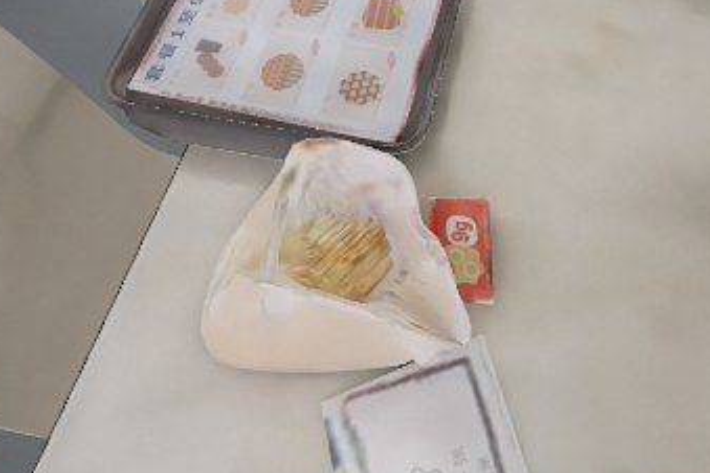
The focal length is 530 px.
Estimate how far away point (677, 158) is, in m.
0.430
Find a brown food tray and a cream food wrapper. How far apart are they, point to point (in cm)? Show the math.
Brown food tray: pixel (135, 105), depth ≈ 44.8 cm
Cream food wrapper: pixel (313, 329), depth ≈ 33.1 cm
Gap in the image plane ≈ 23.7 cm
Depth gap = 44.8 - 33.1 = 11.7 cm
Distance = sqrt(gap in the image plane^2 + depth gap^2) = sqrt(23.7^2 + 11.7^2) = 26.4 cm
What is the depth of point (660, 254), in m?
0.396
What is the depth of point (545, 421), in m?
0.351
